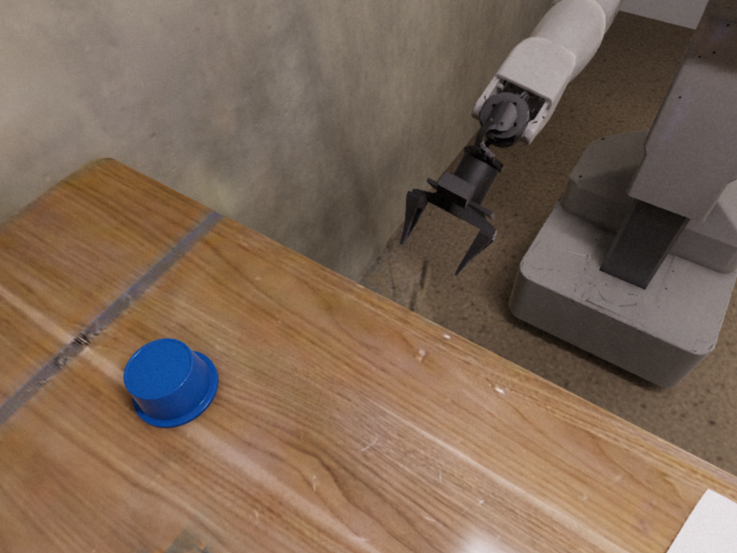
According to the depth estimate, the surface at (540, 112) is 70.2 cm from the camera.
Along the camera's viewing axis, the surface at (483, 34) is 170.1 cm out.
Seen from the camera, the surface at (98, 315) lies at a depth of 57.8 cm.
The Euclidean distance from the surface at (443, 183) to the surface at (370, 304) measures 19.0 cm.
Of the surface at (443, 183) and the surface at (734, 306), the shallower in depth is the surface at (443, 183).
